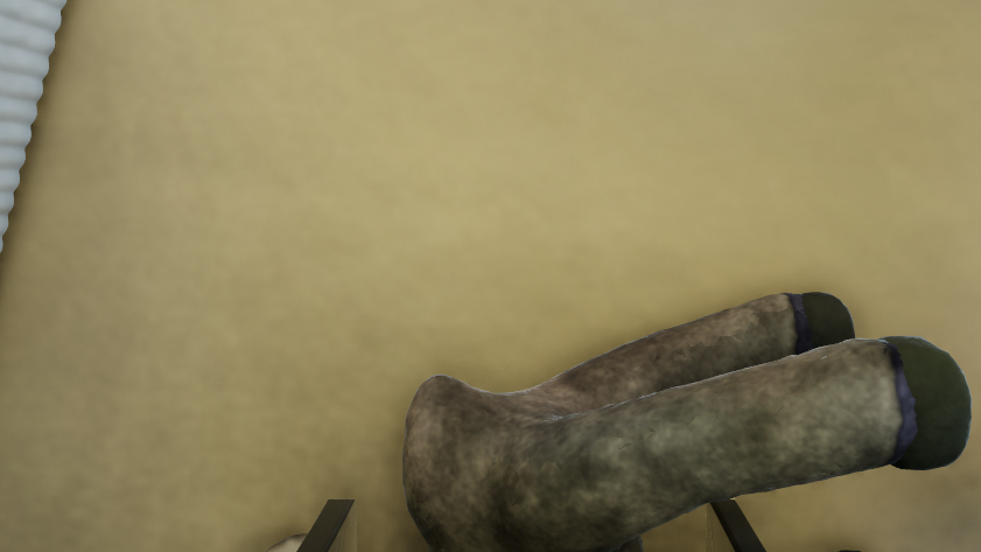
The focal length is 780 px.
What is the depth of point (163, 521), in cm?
22.1
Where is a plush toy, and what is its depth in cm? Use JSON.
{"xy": [574, 516], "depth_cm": 15.8}
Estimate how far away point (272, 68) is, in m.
0.204
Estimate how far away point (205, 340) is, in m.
0.214
